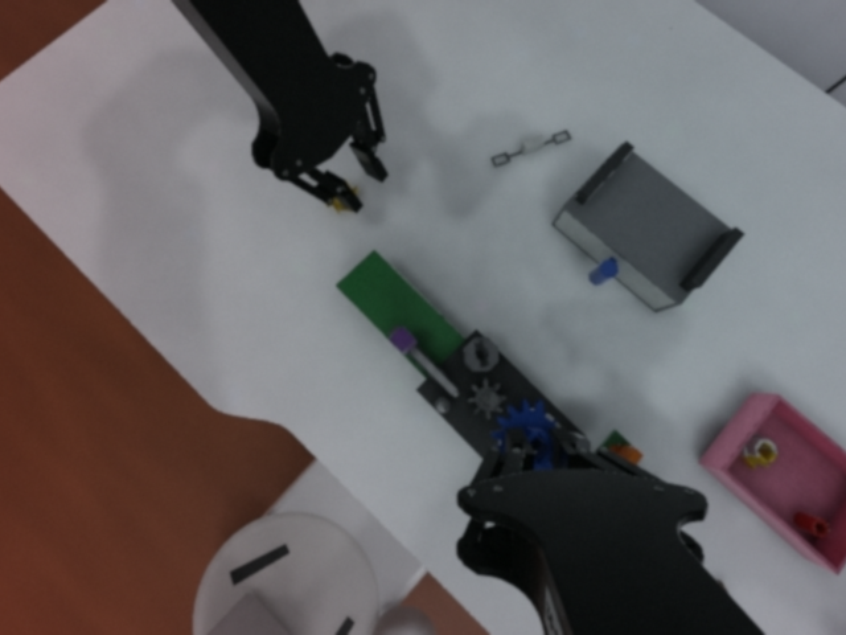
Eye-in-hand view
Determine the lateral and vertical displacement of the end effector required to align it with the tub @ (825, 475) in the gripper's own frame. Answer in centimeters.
Right 24.3 cm, down 5.9 cm
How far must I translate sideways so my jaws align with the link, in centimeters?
Right 3.0 cm
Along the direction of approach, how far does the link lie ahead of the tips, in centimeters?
13.3 cm
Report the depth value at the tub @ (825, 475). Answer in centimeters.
27.5 cm
